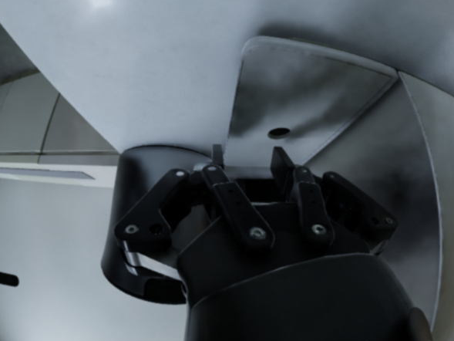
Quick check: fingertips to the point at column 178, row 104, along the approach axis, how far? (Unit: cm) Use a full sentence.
Ignoring sideways offset, the point at column 178, row 104 is ahead of the fingertips along the gripper's axis by 2.2 centimeters.
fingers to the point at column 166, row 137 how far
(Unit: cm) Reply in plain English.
Distance from the fingertips to the point at column 166, row 137: 10.3 centimeters.
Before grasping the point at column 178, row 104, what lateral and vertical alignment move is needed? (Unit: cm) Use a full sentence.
The end effector points straight at the point at column 178, row 104 after shifting 5.5 centimeters left and 3.6 centimeters up.
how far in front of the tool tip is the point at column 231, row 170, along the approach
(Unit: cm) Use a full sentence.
Along where the gripper points, the separation between its tips and the point at column 231, row 170 is 15.4 centimeters.
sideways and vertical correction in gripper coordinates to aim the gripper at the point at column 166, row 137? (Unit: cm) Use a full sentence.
The sideways and vertical offset from the gripper's axis to the point at column 166, row 137 is 7.6 centimeters left and 1.1 centimeters down.
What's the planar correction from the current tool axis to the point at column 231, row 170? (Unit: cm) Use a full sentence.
The alignment correction needed for the point at column 231, row 170 in the gripper frame is 0.9 centimeters right and 9.8 centimeters down.
